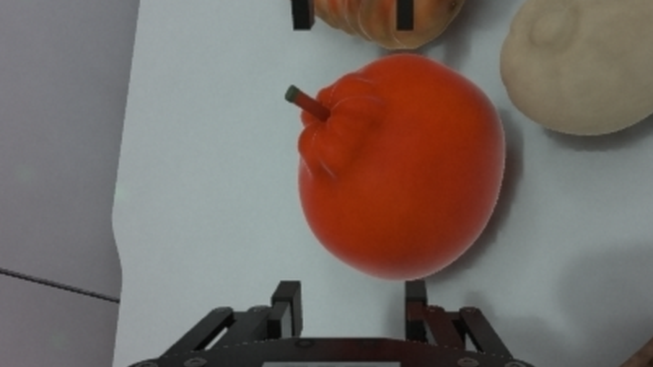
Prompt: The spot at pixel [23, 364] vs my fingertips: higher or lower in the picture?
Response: lower

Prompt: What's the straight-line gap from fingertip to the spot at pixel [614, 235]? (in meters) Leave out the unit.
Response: 0.095

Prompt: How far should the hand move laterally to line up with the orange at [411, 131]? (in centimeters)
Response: 1.9 right

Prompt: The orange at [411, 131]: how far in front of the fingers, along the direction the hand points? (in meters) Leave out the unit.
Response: 0.015

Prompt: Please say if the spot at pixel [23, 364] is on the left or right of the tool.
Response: left

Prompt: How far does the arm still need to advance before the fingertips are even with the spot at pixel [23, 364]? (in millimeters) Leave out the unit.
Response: 139

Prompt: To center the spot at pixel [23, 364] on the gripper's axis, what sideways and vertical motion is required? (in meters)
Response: 0.209 left, 0.092 down

